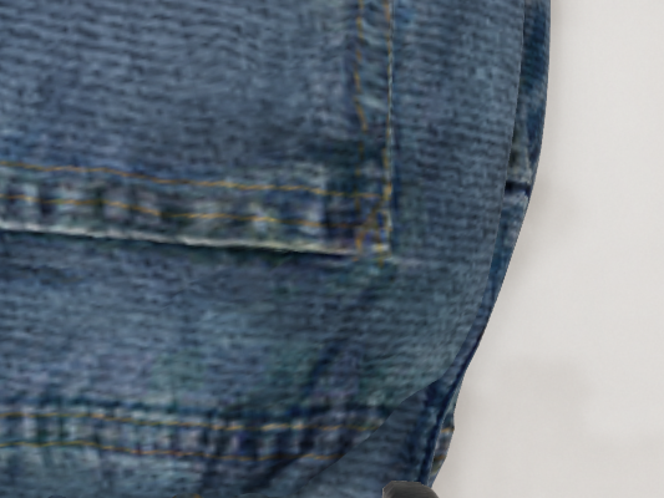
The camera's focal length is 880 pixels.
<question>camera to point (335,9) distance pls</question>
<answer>Around 169 millimeters</answer>
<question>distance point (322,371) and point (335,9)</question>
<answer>Around 70 millimeters</answer>
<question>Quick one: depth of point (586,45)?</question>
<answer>Around 226 millimeters</answer>
